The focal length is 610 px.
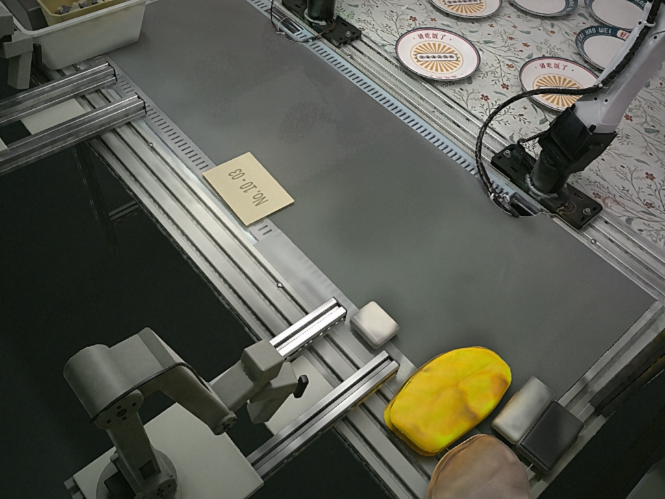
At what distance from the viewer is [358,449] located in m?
0.764

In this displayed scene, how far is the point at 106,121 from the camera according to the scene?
1.043 m

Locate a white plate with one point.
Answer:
(442, 64)

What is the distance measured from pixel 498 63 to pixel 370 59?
274 mm

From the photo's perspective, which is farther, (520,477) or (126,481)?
(520,477)

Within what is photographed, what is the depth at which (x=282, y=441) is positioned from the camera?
0.736 m

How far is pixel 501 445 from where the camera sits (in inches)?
29.46

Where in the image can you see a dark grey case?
[551, 440]

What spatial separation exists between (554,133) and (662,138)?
343 millimetres

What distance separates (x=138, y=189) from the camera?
98.9 cm

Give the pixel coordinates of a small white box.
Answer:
(375, 320)

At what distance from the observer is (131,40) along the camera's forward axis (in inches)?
47.45

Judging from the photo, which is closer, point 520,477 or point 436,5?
point 520,477

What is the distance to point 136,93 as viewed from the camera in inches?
42.48

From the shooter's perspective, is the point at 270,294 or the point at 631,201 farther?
the point at 631,201

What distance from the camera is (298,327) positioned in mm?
824

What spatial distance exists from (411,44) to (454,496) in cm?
92.6

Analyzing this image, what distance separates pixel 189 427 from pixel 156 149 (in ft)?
1.712

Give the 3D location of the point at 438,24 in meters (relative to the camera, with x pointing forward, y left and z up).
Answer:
(1.355, -0.236, 0.503)

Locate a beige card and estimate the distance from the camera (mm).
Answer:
[252, 179], 1018 mm

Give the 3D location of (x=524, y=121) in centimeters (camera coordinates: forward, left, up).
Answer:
(117.9, -37.3, 24.8)
